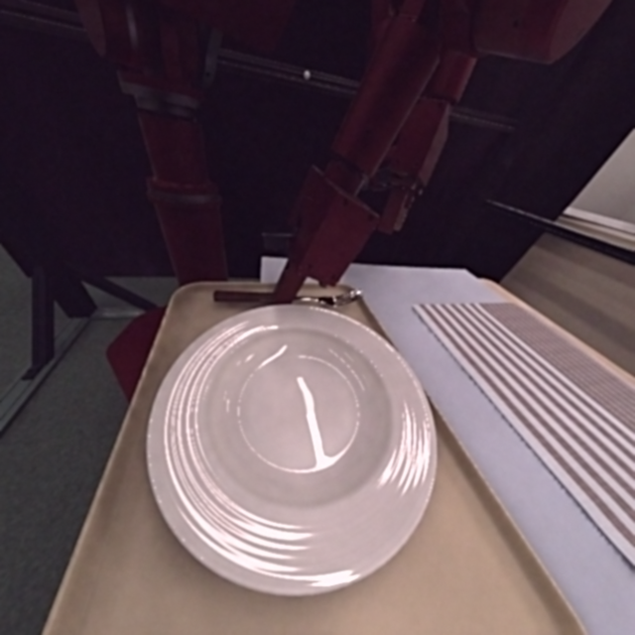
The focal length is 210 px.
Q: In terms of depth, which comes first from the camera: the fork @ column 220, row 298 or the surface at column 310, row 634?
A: the surface at column 310, row 634
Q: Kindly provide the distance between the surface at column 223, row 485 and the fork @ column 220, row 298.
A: 20.4 centimeters
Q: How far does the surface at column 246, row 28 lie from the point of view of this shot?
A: 31.9 centimeters
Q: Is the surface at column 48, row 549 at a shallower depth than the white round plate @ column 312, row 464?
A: no
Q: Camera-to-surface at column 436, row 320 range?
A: 34.7 centimeters
